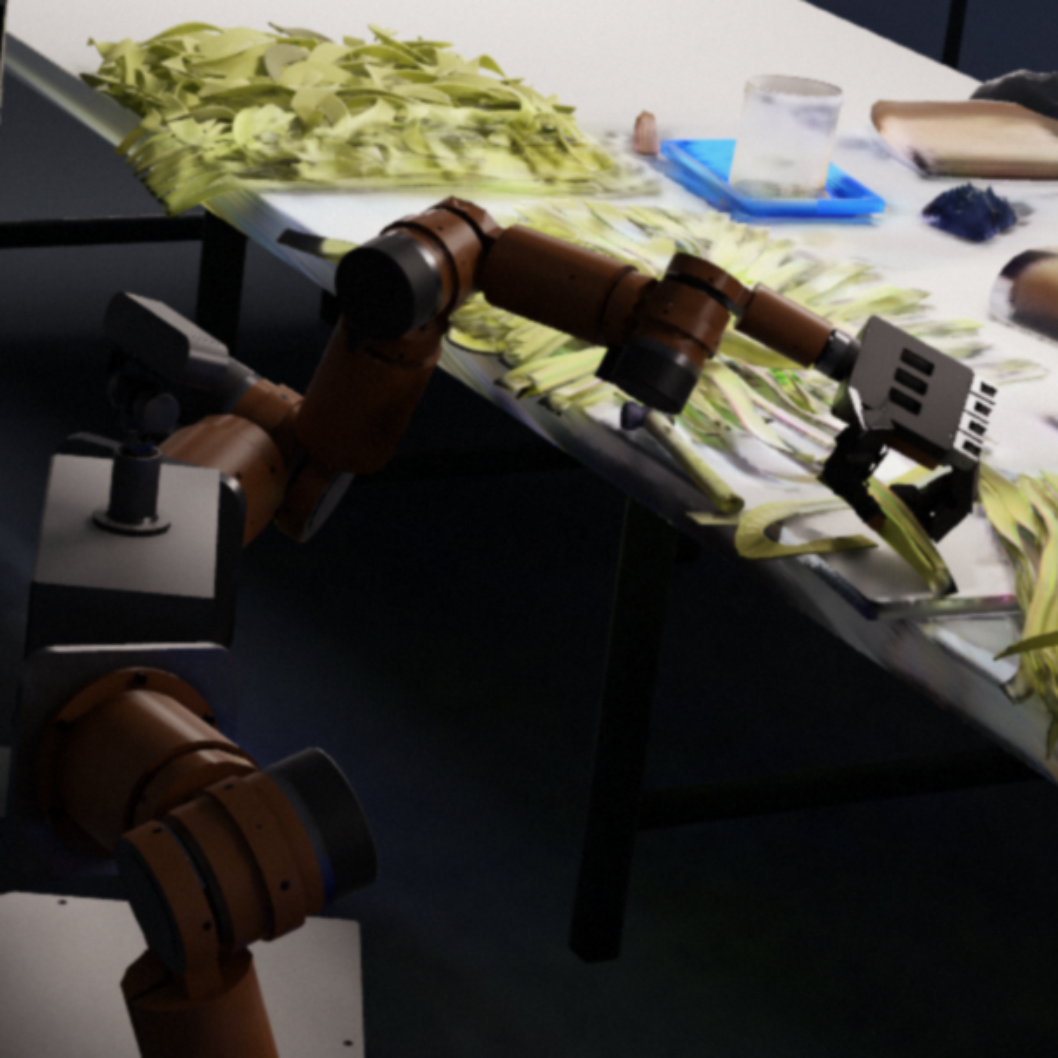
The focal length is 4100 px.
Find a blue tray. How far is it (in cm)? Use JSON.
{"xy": [712, 171], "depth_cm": 542.4}
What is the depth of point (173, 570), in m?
3.61
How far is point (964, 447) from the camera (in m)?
3.95
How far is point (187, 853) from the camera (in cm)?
320.8
